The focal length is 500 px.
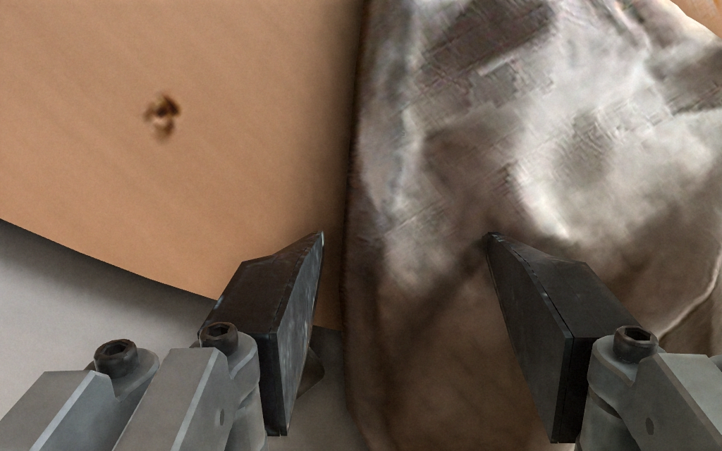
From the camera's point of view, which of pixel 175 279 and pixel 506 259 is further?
pixel 175 279

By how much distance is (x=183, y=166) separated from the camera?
0.13m

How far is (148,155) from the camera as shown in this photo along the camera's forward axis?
0.13 m

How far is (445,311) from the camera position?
13.7cm

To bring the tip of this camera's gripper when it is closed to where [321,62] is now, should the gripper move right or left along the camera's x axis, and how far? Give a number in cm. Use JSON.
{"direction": "left", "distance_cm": 2.2}

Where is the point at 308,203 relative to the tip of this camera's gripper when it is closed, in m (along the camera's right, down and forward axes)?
(-0.026, -0.011, 0.006)

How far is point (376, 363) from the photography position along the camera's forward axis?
0.13m

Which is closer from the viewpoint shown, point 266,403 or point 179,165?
point 266,403

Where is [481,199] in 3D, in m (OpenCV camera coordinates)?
(0.031, -0.007, 0.126)

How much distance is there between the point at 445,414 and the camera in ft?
0.46

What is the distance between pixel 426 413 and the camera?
13.8 cm

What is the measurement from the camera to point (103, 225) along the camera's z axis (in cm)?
12.9

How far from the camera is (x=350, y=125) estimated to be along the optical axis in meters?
0.14

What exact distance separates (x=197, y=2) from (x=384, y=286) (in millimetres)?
87

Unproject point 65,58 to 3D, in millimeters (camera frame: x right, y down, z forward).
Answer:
(-73, -41, 122)

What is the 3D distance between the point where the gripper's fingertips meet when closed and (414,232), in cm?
0.8

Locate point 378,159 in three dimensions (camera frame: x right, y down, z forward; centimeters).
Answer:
(0.5, -1.7, 12.6)

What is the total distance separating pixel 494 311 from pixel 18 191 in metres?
0.13

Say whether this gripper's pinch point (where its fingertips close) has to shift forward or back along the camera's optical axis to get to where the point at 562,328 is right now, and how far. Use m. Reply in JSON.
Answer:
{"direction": "back", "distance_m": 0.058}

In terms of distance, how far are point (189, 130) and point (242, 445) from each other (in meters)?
0.09

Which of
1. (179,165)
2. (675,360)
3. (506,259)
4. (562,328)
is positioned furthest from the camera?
(179,165)

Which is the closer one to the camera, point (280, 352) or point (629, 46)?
point (280, 352)

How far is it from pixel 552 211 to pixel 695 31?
58mm

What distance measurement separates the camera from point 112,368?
64 millimetres

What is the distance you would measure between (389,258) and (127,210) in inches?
2.74

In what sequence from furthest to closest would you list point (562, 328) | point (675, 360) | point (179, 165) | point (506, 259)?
1. point (179, 165)
2. point (506, 259)
3. point (562, 328)
4. point (675, 360)

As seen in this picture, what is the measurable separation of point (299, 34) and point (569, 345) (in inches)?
4.02
